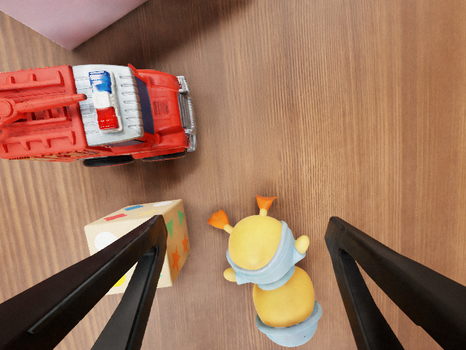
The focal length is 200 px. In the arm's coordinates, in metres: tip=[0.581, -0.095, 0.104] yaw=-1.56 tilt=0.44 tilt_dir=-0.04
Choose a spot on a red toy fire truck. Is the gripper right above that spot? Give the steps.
Red toy fire truck: at (75, 114)
Spot straight below the gripper: (246, 193)
Offset right in the picture ~ -0.091 m
Offset up in the picture ~ 0.056 m
Picture right, in the arm's axes = (cos(yaw), sin(yaw)) = (cos(-1.56), sin(-1.56)) = (0.011, -1.000)
Picture up, in the arm's axes = (-sin(yaw), cos(yaw)) = (1.000, 0.011)
Move = offset right * picture right + offset up * picture up = -0.091 * (0.011, -1.000) + 0.056 * (1.000, 0.011) = (0.055, 0.092) m
Target = tip + move = (0.581, -0.095) + (0.055, 0.092) = (0.636, -0.003) m
Length of the move = sqrt(0.055**2 + 0.092**2) = 0.107 m
Lined up (within 0.02 m)? 0.107 >= 0.02, so no
